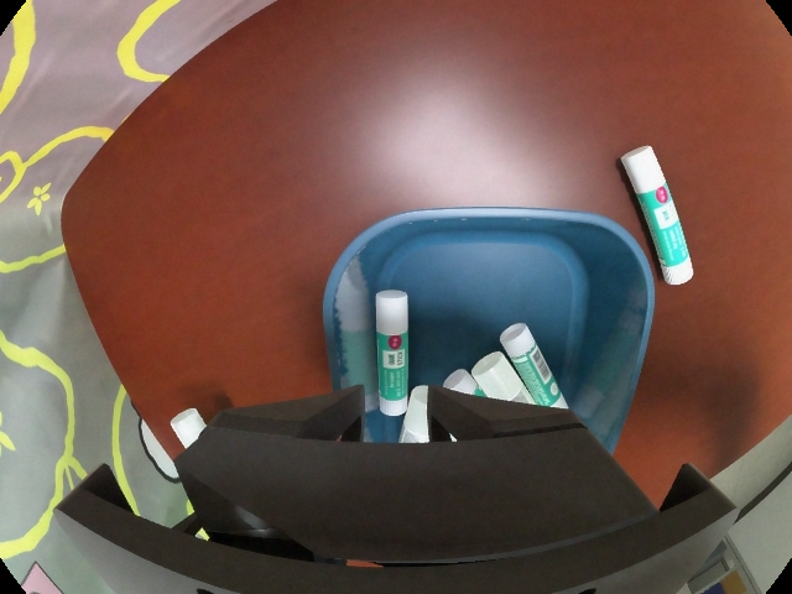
lateral gap from the gripper to pixel (x=614, y=285): 12.1 cm right.
pixel (x=225, y=81) position wrt fingertips: 12.0 cm left; 18.0 cm up; 8.5 cm forward.
hand lateral shift for pixel (x=134, y=173): 22.1 cm left.
gripper-frame up/down to pixel (x=134, y=173): 12.8 cm up.
forward distance from the jaw tips along the gripper's axis to pixel (x=134, y=173): 10.0 cm.
